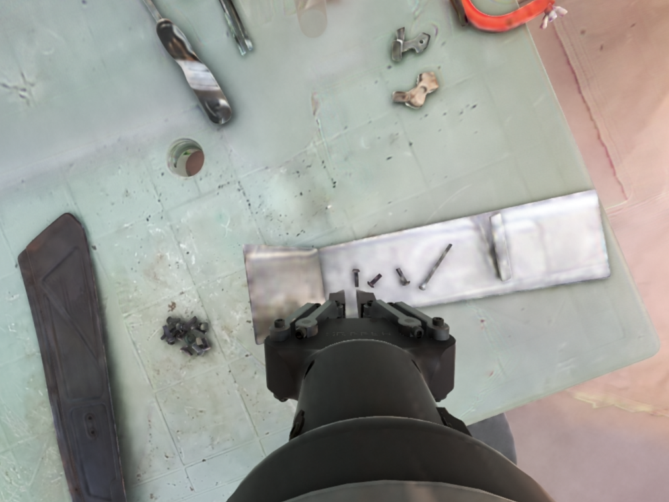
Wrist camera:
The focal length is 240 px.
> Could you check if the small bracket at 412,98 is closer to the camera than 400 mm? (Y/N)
Y.
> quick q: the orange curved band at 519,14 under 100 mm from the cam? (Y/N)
N.
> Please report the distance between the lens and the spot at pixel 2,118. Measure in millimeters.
288 mm from the camera.
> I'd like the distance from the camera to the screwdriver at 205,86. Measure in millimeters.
Close to 258 mm.
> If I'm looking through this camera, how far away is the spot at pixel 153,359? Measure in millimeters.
Maybe 288 mm.
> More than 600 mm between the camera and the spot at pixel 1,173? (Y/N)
N.
